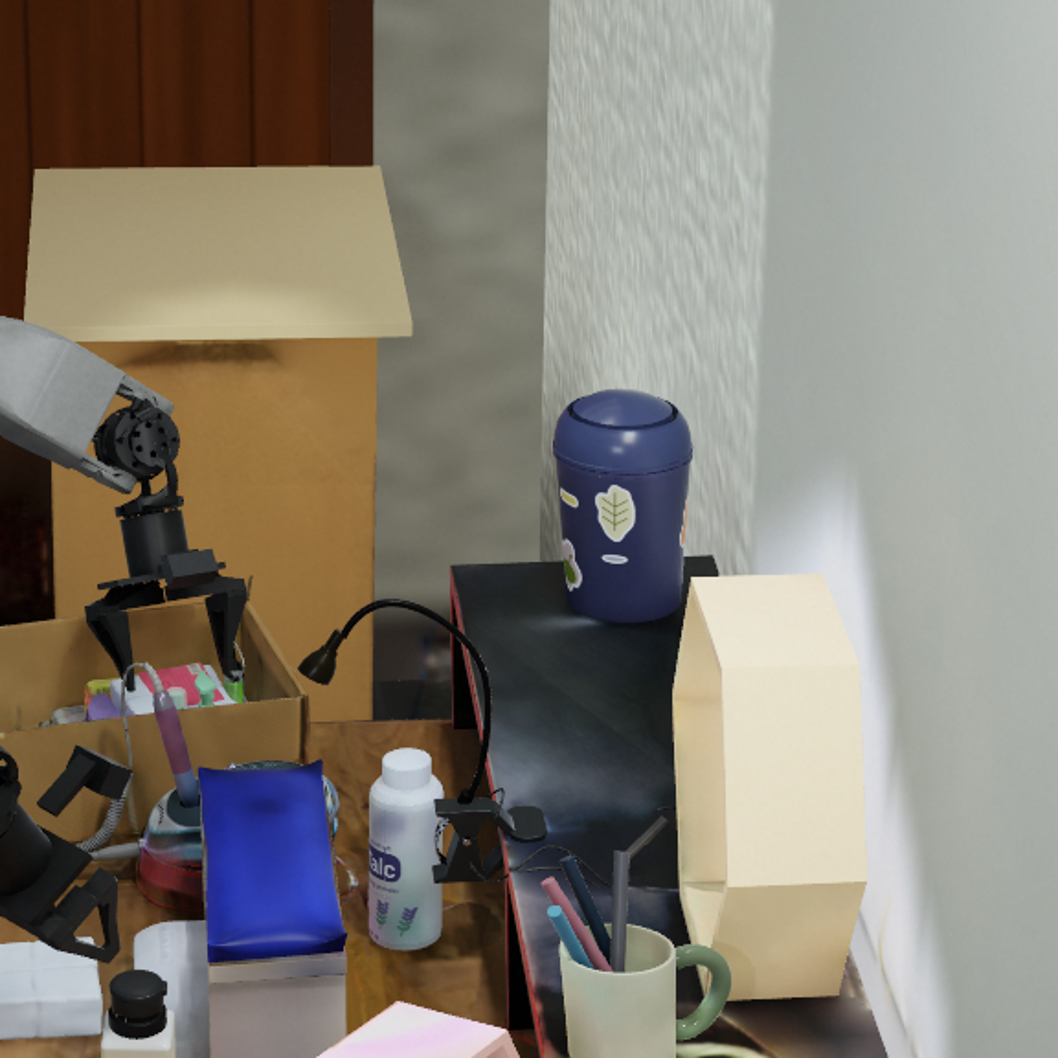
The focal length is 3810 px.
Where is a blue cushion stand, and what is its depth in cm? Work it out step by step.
Position in the image: (248, 886)
Edge pixels: (204, 913), (339, 907)
Apparent size = sqrt((339 - 204)^2 + (913 - 907)^2) = 135 px
Actual size: about 10.5 cm
Distance from the camera = focal length * actual size / apparent size = 3810 * 10.5 / 135 = 296.3 cm
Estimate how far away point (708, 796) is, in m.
2.961
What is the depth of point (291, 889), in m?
2.948
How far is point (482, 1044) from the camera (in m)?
2.581
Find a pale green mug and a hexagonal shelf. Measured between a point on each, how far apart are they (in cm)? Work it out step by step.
Pale green mug: pixel (590, 998), depth: about 268.0 cm
Hexagonal shelf: pixel (779, 713), depth: about 270.9 cm
Offset in the image plane: about 24.0 cm
Depth offset = 270.9 - 268.0 = 2.9 cm
Total distance = sqrt(offset in the image plane^2 + depth offset^2) = sqrt(24.0^2 + 2.9^2) = 24.2 cm
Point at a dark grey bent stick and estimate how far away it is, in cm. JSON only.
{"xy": [621, 882], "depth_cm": 271.8}
